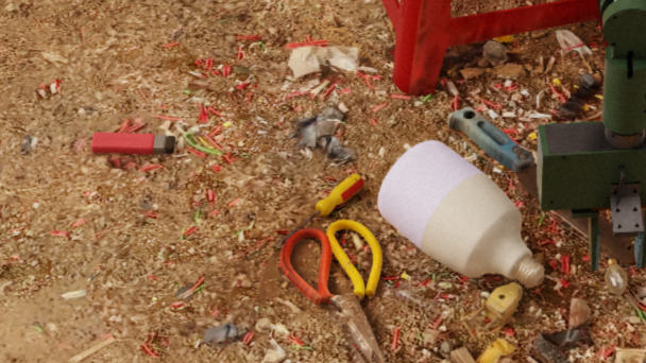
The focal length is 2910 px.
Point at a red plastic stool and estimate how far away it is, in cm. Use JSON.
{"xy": [419, 46], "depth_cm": 296.3}
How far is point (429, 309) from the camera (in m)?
2.790
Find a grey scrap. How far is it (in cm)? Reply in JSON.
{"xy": [327, 126], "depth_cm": 297.1}
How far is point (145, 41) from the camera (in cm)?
308.3
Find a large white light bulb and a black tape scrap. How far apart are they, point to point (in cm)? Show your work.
Large white light bulb: pixel (472, 224), depth ≈ 275.8 cm
Black tape scrap: pixel (551, 352), depth ≈ 273.4 cm
Gap in the image plane ≈ 14.1 cm
Depth gap = 275.8 - 273.4 = 2.4 cm
Straight-line distance = sqrt(gap in the image plane^2 + depth gap^2) = sqrt(14.1^2 + 2.4^2) = 14.3 cm
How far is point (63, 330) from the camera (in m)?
2.792
